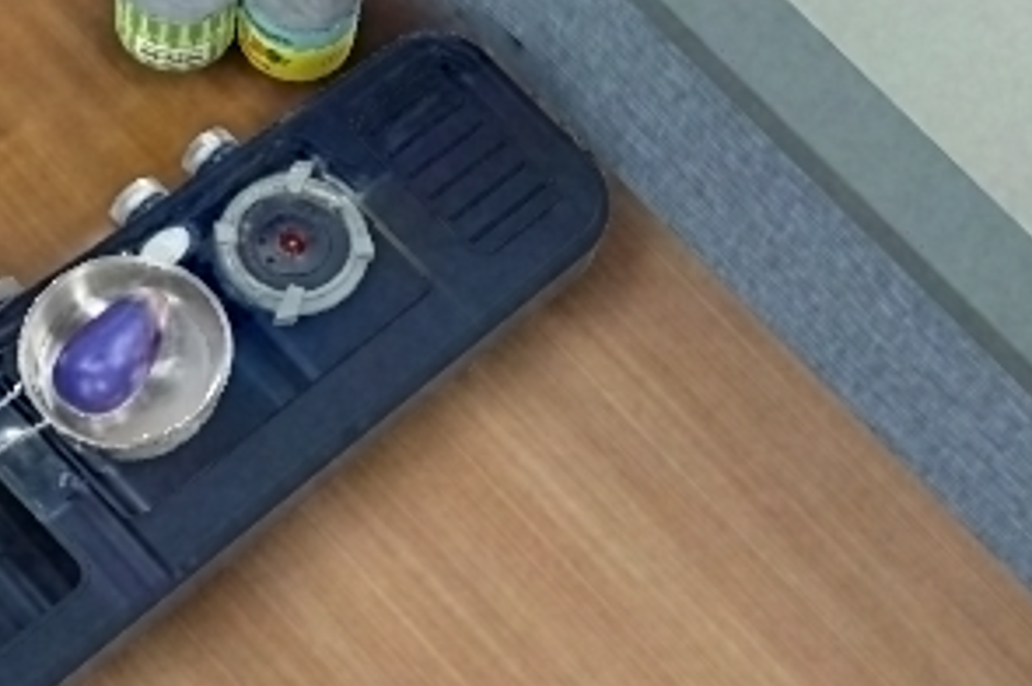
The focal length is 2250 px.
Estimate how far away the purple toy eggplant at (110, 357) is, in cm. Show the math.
Actual size ≈ 6.9 cm
Edge pixels: (63, 405), (167, 301)
Apparent size = sqrt((167 - 63)^2 + (405 - 301)^2) = 147 px
Distance = focal length * actual size / apparent size = 2250 * 6.9 / 147 = 105.6 cm
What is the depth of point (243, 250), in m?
1.132
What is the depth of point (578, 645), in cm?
112.6
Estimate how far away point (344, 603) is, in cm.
110.5
